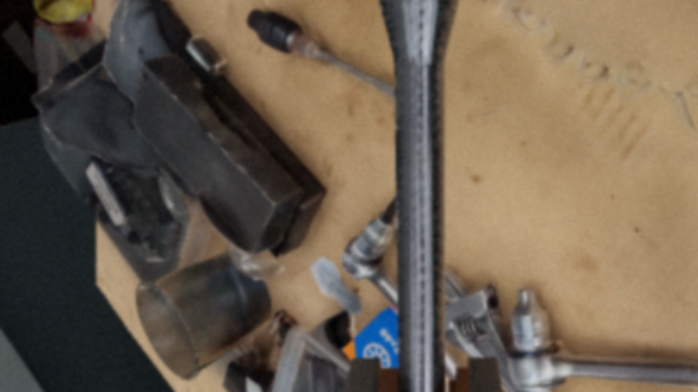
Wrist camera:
What's the range from the camera to the dark rectangular block? Answer: 42.2 cm.
Width across the dark rectangular block, please. Answer: 6.6 cm.
real length of the dark rectangular block? Answer: 15.3 cm.
Guess how far the pale flat scrap is from the lens. Answer: 48.7 cm.
